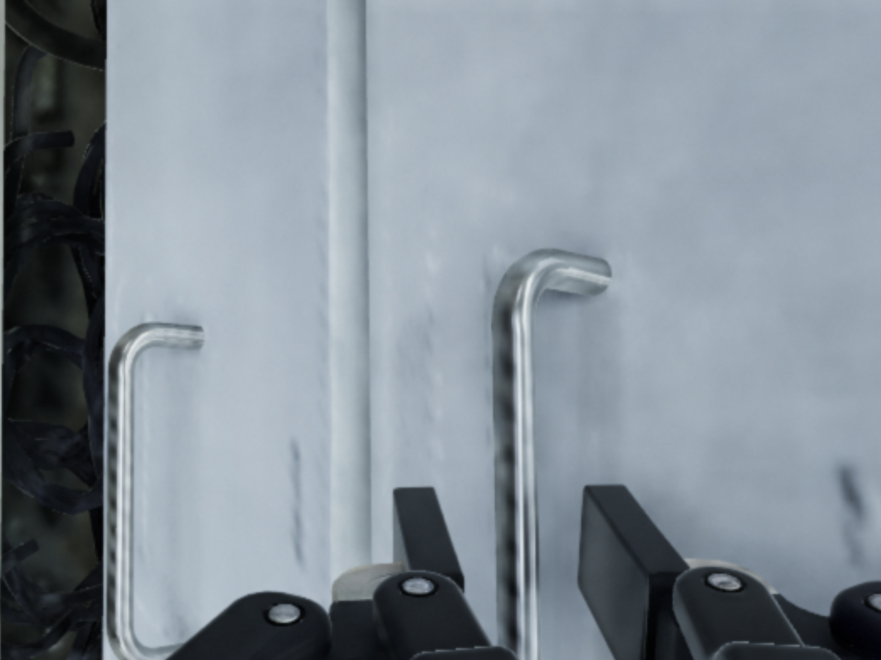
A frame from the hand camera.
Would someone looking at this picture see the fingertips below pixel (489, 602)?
No.
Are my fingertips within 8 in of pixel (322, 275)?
yes
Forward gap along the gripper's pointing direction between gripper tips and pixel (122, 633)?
3.3 in more.
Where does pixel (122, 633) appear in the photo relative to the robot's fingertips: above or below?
Pixel (122, 633) appears below the robot's fingertips in the photo.
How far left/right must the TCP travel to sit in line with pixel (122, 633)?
3.7 in left.
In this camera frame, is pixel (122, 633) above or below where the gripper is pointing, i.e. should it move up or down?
In the picture, down.
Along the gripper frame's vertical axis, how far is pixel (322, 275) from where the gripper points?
Move 1.3 in up.
